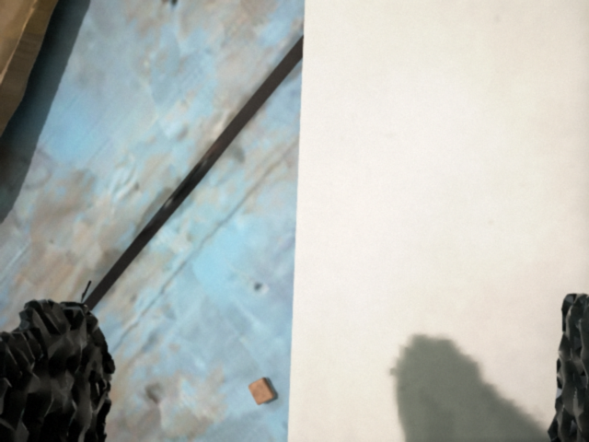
Relative to the end effector, the spot at (147,271) falls on the left.
With respect to the gripper tips, the lateral displacement of the spot at (147,421) is 0.07 m left.
The camera sees the small reddish-brown block at a depth of 0.23 m.
The gap from the gripper tips to the spot at (352,158) is around 0.07 m.
